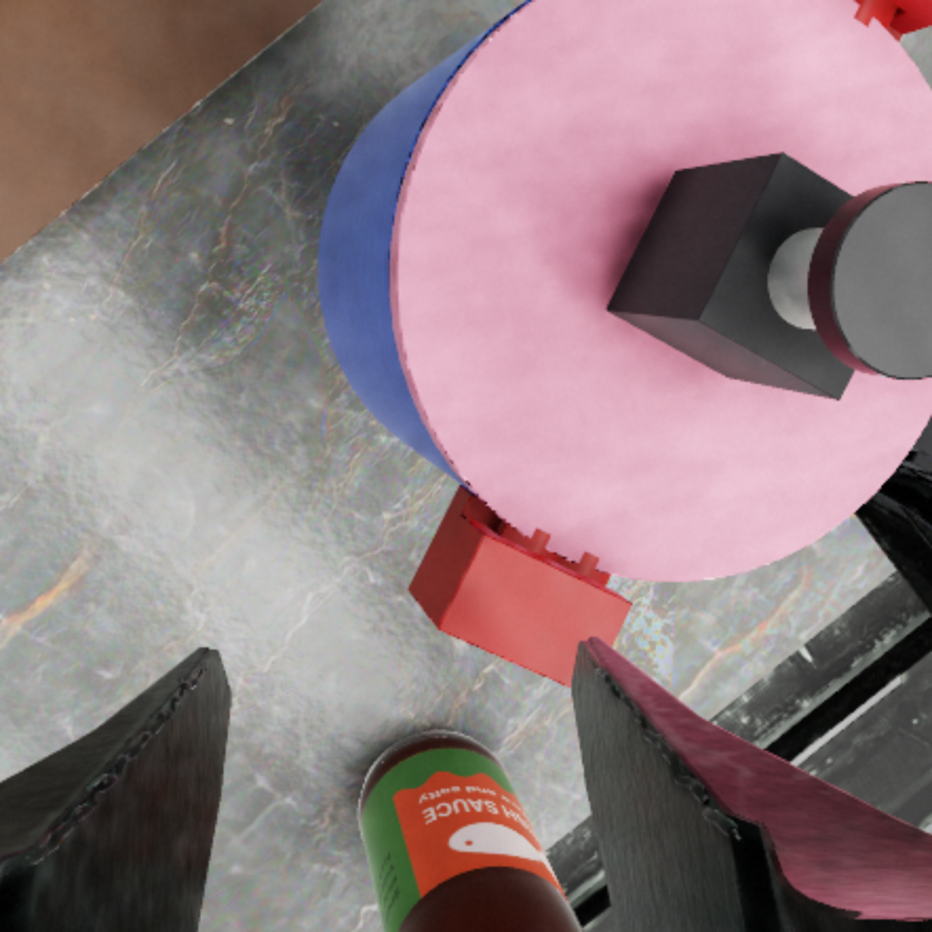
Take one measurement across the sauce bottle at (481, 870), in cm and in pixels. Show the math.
Actual size ≈ 4.9 cm
Edges: (375, 894), (545, 857)
Size in the image = √((545 − 375)² + (894 − 857)²) = 174 px
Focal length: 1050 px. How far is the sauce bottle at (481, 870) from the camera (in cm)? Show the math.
Distance from the camera = focal length × actual size / size in the image = 1050 × 4.9 / 174 = 29.6 cm
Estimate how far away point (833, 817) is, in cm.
7.8
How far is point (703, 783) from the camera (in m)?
0.086
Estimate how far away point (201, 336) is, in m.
0.303
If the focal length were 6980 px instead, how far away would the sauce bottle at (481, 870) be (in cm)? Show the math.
Distance from the camera = focal length × actual size / size in the image = 6980 × 4.9 / 174 = 196.6 cm
